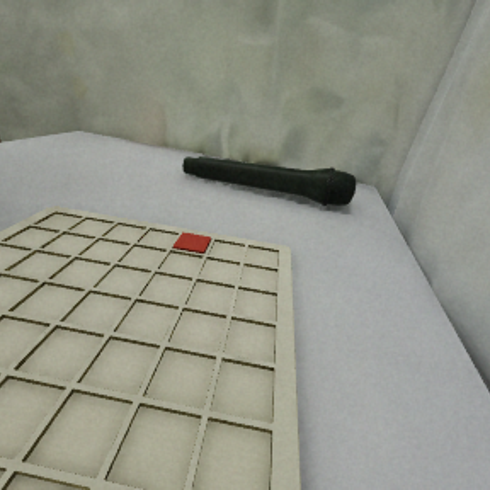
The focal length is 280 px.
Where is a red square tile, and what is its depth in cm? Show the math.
Position in the image: (184, 242)
Opposite edges: (177, 240), (209, 245)
Size in pixels = sqrt((209 - 177)^2 + (245 - 240)^2) = 32 px
Real size ≈ 2.7 cm
Distance from the camera = focal length * real size / size in pixels = 280 * 2.7 / 32 = 23.6 cm
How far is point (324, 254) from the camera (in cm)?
26.0
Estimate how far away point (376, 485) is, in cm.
10.8
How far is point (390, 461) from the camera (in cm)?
11.6
